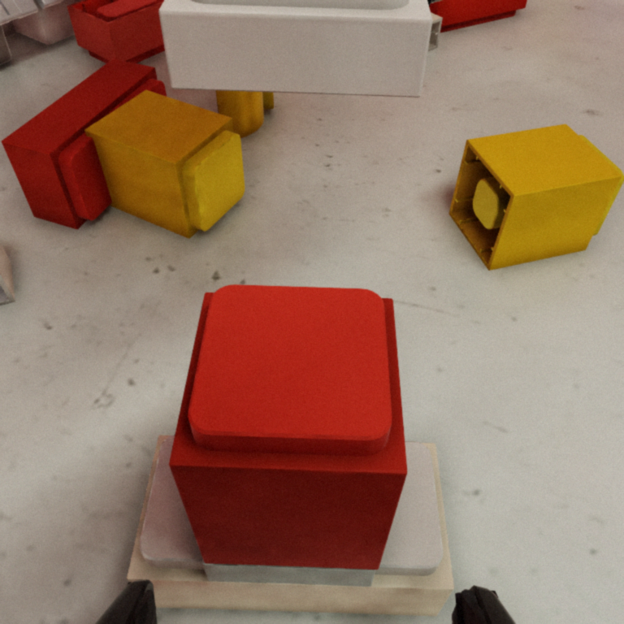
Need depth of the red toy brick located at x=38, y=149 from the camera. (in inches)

7.4 inches

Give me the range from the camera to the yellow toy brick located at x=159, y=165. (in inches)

7.4 inches

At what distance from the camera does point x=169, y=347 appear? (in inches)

6.9 inches

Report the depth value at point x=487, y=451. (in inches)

6.1 inches

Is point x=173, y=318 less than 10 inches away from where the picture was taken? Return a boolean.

true

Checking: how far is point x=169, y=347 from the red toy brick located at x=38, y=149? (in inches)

3.1 inches

